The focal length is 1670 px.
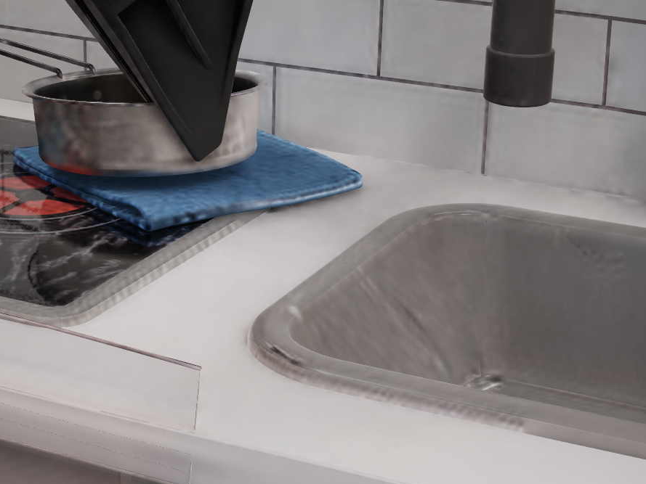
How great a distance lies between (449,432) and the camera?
1.574ft

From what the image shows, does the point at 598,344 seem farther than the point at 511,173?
No

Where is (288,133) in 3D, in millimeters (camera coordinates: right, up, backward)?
(-15, 49, -751)

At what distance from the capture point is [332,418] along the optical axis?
0.49 meters

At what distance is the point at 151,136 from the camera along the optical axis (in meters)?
0.63

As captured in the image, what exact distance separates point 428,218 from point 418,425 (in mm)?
176

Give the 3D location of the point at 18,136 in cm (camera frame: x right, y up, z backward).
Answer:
(-13.4, 4.7, -73.6)

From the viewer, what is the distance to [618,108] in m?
0.68

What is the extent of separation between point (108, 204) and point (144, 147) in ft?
0.09

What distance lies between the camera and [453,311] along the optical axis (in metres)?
0.66

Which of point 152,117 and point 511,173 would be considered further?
point 511,173

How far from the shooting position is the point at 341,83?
73.2 centimetres

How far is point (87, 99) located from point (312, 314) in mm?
195

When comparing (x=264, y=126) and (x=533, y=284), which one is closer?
(x=533, y=284)

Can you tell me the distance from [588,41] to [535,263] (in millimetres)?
98

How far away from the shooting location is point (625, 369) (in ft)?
2.12

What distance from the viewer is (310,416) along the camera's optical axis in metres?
0.49
